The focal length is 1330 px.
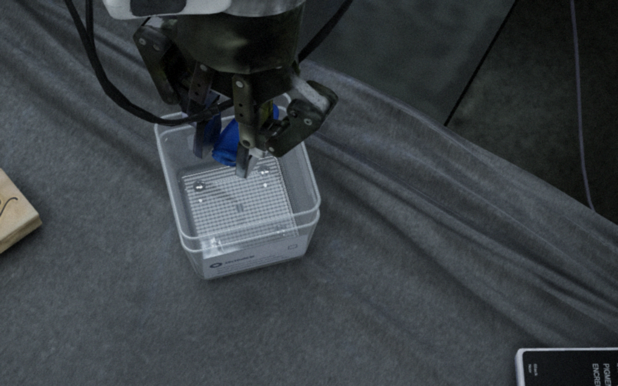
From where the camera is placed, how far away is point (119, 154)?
1.048 meters

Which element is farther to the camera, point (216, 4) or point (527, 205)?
point (527, 205)

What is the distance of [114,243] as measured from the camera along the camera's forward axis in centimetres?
101.5

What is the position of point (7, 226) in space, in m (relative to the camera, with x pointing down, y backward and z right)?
(0.025, -0.991, -0.225)

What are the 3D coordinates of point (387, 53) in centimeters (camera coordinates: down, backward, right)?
(-11.5, -109.3, 6.4)

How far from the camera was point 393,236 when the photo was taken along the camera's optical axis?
1.005 metres

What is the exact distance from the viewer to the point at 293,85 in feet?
2.646

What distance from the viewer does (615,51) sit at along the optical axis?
1955 mm

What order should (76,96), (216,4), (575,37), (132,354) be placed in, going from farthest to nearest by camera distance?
(575,37) → (76,96) → (132,354) → (216,4)

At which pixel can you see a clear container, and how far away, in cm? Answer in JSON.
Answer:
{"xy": [235, 250], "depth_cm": 94.4}

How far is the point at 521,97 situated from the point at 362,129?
0.906 m

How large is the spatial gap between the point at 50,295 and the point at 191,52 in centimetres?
29.7

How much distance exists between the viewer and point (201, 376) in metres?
0.969

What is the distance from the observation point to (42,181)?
103.8 centimetres

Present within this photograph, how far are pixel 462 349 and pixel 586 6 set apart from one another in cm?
112.6

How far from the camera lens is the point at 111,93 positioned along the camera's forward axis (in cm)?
80.5

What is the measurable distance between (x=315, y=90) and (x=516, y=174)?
0.928 ft

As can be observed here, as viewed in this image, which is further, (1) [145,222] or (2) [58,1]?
(2) [58,1]
